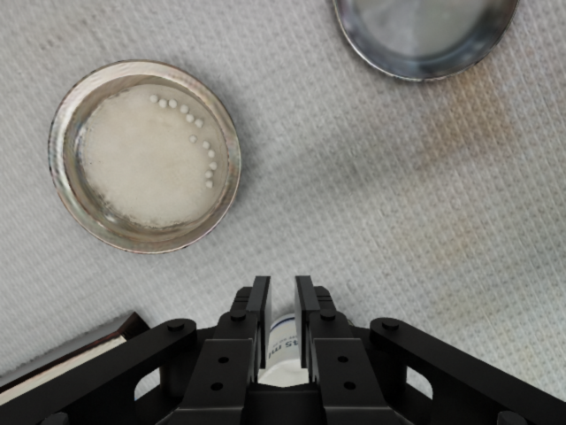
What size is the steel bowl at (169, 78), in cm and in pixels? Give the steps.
Physical span ≈ 13.5 cm
Edges: (145, 59), (145, 254)
Span in the image = 254 − 59 = 195 px
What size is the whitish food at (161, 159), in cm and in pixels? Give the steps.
Physical span ≈ 3.3 cm
Edges: (133, 161), (177, 158)
Span in the image = √((177 − 133)² + (161 − 158)²) = 44 px
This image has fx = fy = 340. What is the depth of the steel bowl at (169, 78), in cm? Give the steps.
Distance from the camera = focal length × physical span / span in the image = 340 × 13.5 / 195 = 23.5 cm
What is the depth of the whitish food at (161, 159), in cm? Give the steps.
Distance from the camera = focal length × physical span / span in the image = 340 × 3.3 / 44 = 25.5 cm
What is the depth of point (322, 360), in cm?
7.7
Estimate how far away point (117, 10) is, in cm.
25.8
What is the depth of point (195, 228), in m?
0.248
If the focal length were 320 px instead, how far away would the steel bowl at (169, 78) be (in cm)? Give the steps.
Distance from the camera = focal length × physical span / span in the image = 320 × 13.5 / 195 = 22.2 cm
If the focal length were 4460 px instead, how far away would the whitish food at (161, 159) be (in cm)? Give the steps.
Distance from the camera = focal length × physical span / span in the image = 4460 × 3.3 / 44 = 334.5 cm
